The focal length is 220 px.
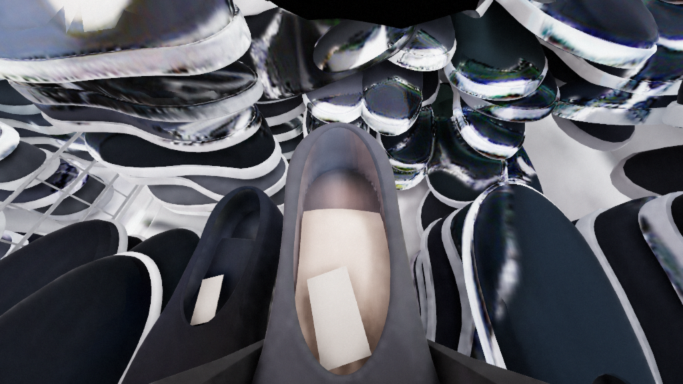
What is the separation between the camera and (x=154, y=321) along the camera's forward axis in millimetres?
172

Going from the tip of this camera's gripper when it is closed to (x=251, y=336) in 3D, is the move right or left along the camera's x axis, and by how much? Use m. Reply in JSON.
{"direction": "left", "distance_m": 0.066}

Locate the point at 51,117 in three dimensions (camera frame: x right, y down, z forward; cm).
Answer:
(-30.2, -7.8, 22.6)

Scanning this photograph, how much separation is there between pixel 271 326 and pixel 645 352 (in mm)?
258

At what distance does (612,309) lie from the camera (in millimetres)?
124

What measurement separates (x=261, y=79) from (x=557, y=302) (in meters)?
0.32

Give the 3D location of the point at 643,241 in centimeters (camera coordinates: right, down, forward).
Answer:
(22.8, 3.8, 16.4)

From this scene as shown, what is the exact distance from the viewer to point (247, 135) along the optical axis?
0.22m

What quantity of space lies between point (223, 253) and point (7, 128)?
0.41 meters

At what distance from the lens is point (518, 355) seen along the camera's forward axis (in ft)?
0.39

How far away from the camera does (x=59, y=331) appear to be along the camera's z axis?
132 millimetres

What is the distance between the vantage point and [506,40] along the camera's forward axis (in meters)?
0.24

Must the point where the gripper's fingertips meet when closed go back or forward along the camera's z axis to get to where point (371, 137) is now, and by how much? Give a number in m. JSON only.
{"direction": "forward", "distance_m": 0.024}

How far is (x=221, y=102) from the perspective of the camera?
0.19 meters

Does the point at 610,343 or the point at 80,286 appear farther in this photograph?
the point at 80,286

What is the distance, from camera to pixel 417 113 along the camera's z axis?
0.947ft

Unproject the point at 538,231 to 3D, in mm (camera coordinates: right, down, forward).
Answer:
(141, 28, 156)

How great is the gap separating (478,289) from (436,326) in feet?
0.34

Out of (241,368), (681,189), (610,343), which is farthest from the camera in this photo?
(681,189)

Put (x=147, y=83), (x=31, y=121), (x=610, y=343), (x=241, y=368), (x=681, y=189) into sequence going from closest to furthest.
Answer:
(x=241, y=368) → (x=610, y=343) → (x=147, y=83) → (x=681, y=189) → (x=31, y=121)

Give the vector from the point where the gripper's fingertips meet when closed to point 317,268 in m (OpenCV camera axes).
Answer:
(-0.013, -0.033, 0.010)

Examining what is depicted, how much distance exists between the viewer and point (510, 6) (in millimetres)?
233

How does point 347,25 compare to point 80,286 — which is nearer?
point 80,286

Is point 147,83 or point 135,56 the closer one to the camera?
point 135,56

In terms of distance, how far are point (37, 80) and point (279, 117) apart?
8.84 inches

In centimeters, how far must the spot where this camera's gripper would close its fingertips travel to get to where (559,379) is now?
10.6

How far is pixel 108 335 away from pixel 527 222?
0.993 ft
